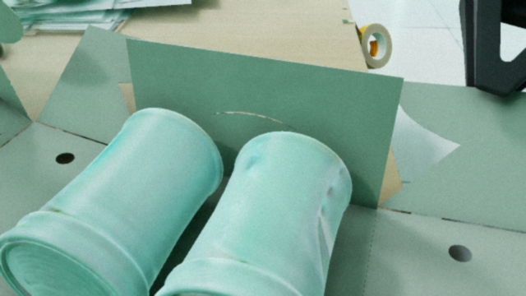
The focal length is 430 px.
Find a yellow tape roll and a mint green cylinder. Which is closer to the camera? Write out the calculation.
Yellow tape roll: pixel (383, 39), depth ≈ 41.0 cm
Mint green cylinder: pixel (116, 196), depth ≈ 14.6 cm
Comparison: 14.6 < 41.0
Closer: mint green cylinder
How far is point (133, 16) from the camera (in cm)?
40.0
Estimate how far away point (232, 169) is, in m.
0.219
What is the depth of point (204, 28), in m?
0.379
